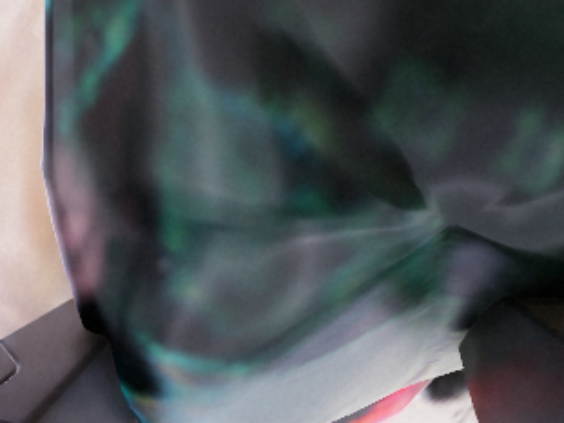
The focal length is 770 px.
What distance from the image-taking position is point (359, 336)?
84 millimetres

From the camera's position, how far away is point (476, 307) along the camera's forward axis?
9.4cm

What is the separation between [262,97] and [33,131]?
0.10 m

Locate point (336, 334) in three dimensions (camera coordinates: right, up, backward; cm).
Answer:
(0.6, -1.3, -8.0)

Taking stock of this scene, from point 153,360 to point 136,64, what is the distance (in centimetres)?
2.9

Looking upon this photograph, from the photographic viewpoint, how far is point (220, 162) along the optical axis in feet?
0.22

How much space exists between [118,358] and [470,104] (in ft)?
0.14

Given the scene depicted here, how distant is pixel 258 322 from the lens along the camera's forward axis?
7.4 centimetres

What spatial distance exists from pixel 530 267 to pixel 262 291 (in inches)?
1.12

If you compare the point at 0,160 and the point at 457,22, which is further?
the point at 0,160

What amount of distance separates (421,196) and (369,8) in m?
0.02

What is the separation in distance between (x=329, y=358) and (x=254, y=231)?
0.02 metres

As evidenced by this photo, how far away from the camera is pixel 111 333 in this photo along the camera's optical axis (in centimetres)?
7.5

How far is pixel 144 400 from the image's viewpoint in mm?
80

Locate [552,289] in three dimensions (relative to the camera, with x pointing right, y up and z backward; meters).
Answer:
(0.029, -0.008, -0.085)

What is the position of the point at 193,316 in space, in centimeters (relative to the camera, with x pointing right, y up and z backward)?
(-0.8, -1.0, -7.3)

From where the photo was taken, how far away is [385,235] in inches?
2.80

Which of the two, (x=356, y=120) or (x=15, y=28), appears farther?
(x=15, y=28)

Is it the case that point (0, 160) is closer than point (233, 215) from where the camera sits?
No

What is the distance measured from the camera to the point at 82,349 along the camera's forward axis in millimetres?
73

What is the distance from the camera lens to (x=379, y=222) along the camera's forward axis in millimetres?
70
